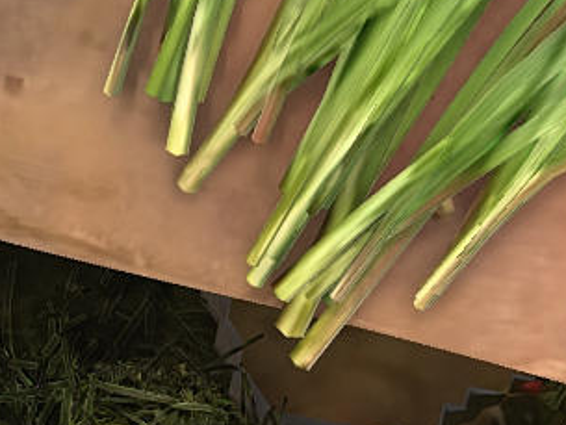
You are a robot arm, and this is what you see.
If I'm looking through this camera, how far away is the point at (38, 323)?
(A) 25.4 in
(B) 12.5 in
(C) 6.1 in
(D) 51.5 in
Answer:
(A)
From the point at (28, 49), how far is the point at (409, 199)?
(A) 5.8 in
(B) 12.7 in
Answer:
(A)
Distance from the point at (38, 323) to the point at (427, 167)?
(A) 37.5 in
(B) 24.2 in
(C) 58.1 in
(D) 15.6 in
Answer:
(D)
